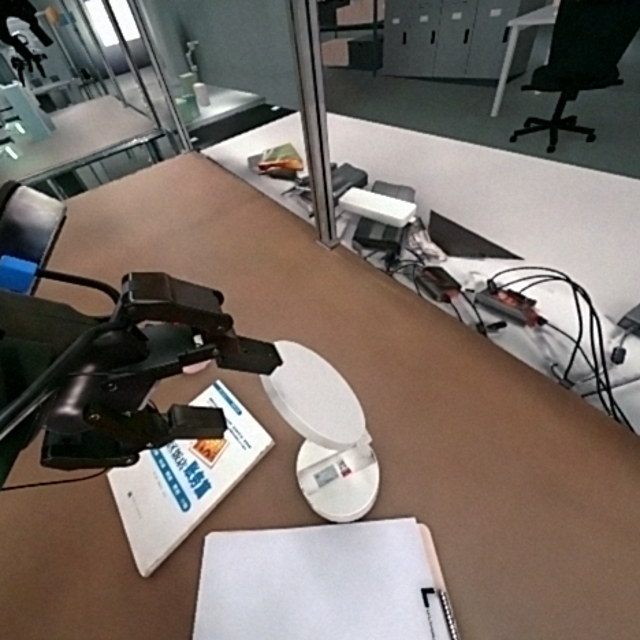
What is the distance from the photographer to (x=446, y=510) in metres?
0.488

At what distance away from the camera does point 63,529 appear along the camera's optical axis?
1.592 ft

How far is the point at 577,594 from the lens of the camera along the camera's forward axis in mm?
437

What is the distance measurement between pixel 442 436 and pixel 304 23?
732mm

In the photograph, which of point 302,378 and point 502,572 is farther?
point 502,572

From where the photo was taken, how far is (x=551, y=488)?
50.0 centimetres

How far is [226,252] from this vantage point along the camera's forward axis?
35.77 inches

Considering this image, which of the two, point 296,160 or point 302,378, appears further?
point 296,160

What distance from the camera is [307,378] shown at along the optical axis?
310 mm

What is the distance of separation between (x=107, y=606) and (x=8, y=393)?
51.4cm

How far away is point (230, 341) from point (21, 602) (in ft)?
1.905

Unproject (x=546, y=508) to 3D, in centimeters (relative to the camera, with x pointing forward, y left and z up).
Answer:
(48.7, -28.1, -23.3)

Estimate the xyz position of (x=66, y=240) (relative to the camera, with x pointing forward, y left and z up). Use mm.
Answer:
(1064, 1000, 318)

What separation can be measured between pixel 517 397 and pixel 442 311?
0.657 feet

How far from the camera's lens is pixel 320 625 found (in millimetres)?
418

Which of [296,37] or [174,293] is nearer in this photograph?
[174,293]

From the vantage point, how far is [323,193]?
754 millimetres
